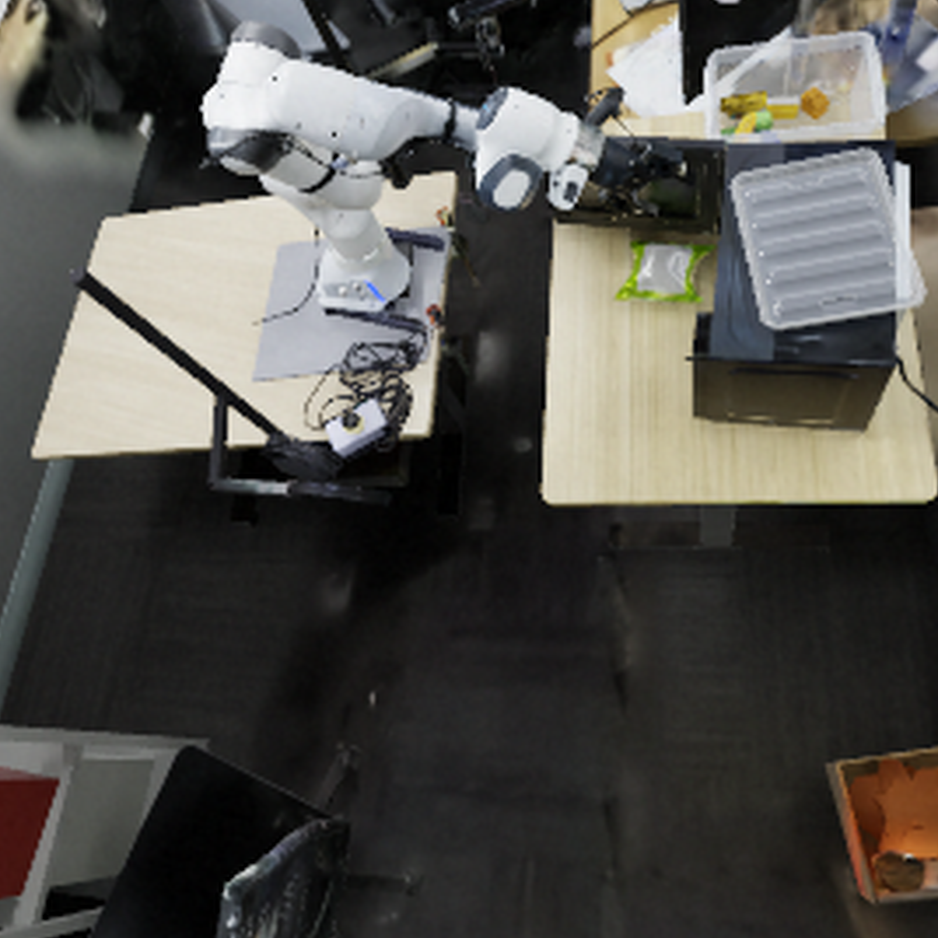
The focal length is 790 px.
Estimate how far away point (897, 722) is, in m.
1.974
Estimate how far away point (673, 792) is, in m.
2.028
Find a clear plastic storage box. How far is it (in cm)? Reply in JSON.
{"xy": [852, 57], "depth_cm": 158.4}
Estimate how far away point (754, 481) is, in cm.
139.4
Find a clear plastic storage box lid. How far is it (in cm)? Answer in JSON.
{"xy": [859, 257], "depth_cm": 123.1}
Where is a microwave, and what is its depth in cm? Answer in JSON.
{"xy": [757, 369], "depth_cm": 123.3}
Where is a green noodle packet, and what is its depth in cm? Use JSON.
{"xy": [666, 264], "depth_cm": 155.1}
